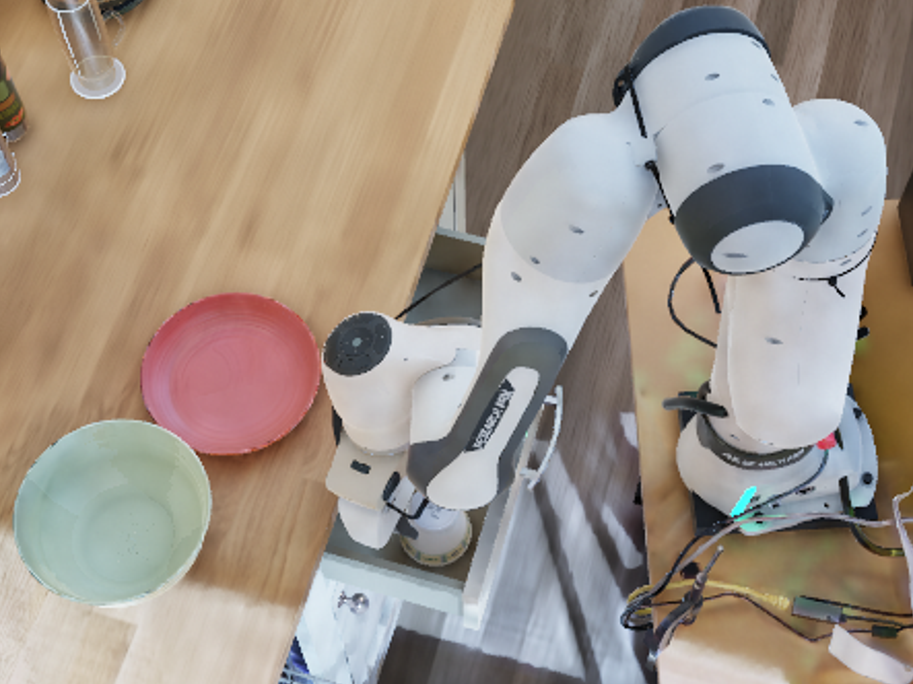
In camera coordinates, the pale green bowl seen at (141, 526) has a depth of 1.54m.
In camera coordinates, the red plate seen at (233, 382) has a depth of 1.62m.
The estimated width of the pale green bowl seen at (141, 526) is 0.19m.
